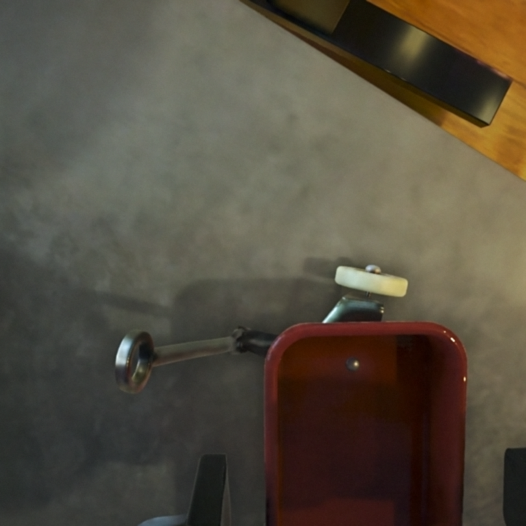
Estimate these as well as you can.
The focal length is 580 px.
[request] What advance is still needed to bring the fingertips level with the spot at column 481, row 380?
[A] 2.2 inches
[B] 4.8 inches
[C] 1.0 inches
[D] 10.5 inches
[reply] C
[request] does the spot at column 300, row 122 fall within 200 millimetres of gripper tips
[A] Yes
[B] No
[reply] A
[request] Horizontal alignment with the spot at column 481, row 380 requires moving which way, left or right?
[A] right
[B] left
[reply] A
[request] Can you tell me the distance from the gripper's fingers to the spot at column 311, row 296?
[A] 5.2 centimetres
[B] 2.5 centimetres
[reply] A
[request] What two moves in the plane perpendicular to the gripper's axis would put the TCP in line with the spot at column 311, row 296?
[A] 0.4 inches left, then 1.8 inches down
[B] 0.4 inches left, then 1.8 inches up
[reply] B
